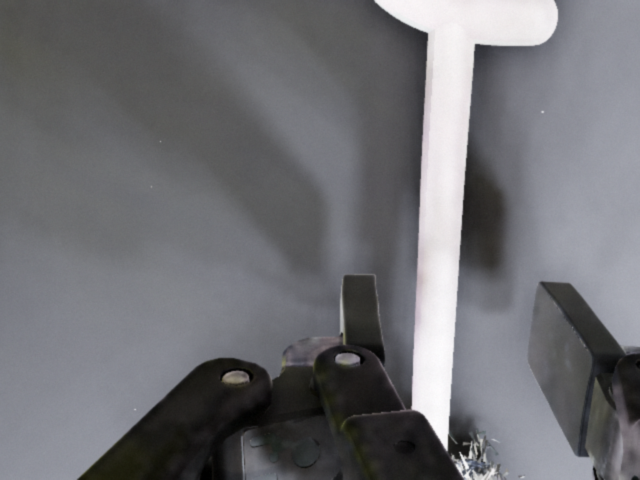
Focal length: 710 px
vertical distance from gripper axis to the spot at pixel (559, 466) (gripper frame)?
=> Just 2.1 in down.
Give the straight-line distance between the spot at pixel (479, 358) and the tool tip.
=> Around 1.0 in to the spot at pixel (479, 358).
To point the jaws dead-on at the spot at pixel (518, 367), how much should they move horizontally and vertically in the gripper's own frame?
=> Shift 0.9 in right and 0.9 in down.
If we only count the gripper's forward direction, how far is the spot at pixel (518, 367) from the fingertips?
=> 0.5 in.
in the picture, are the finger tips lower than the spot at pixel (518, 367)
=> No.
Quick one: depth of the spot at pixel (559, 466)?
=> 7.9 in or so.
